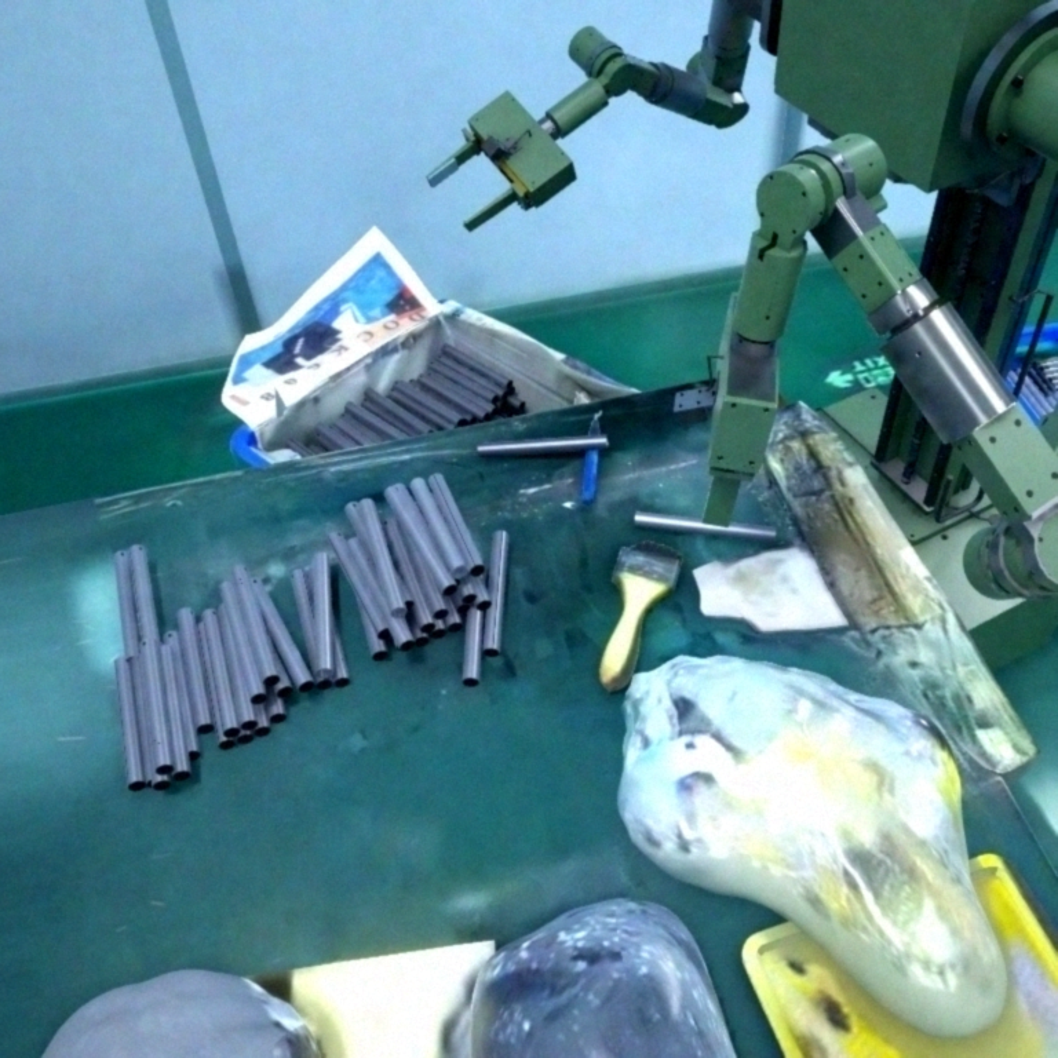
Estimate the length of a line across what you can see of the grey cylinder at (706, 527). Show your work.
Real span ≈ 13.9 cm
Endpoints: (635, 519), (775, 535)
Span in pixels = √((775 − 635)² + (535 − 519)²) = 141 px
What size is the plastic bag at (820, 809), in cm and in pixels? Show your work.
Real span ≈ 31.9 cm
Endpoints: (629, 688), (986, 914)
Span in pixels = √((986 − 629)² + (914 − 688)²) = 423 px
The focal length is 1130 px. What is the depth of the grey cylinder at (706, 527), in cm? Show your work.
Distance from the camera = focal length × real span ÷ span in pixels = 1130 × 13.9 ÷ 141 = 111.4 cm
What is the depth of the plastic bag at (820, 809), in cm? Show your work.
Distance from the camera = focal length × real span ÷ span in pixels = 1130 × 31.9 ÷ 423 = 85.2 cm
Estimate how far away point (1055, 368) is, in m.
2.106
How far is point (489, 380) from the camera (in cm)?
170.7
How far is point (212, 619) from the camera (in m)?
1.058
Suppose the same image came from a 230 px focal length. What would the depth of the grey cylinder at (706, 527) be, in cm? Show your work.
Distance from the camera = focal length × real span ÷ span in pixels = 230 × 13.9 ÷ 141 = 22.7 cm
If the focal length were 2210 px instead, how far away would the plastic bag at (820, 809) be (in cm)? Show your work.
Distance from the camera = focal length × real span ÷ span in pixels = 2210 × 31.9 ÷ 423 = 166.7 cm
